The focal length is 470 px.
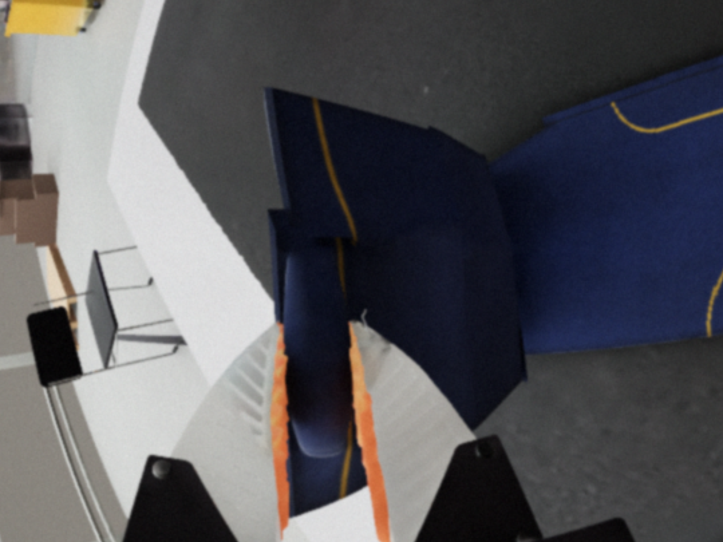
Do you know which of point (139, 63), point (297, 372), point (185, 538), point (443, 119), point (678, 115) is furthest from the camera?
point (139, 63)

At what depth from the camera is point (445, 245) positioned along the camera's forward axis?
16.0 centimetres

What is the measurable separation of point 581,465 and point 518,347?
0.442ft

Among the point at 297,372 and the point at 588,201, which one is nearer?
the point at 297,372

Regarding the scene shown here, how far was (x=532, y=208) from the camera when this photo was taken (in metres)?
0.29

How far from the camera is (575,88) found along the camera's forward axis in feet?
0.88

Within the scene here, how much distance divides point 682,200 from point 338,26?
1.092 ft

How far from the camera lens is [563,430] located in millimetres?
303

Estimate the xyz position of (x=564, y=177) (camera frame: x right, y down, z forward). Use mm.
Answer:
(128, -57, 275)

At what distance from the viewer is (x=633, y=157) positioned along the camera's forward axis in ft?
0.79

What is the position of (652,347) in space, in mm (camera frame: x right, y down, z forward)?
(181, 49, 254)

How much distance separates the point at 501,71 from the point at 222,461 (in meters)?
0.31

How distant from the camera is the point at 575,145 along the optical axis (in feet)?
0.87

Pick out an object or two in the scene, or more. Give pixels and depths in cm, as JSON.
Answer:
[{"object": "blue trousers", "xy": [620, 206], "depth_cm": 25.2}]

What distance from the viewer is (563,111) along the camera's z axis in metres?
0.27

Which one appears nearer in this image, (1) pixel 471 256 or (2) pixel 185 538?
(2) pixel 185 538

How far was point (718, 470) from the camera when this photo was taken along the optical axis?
0.732ft

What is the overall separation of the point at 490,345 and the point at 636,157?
0.15 metres
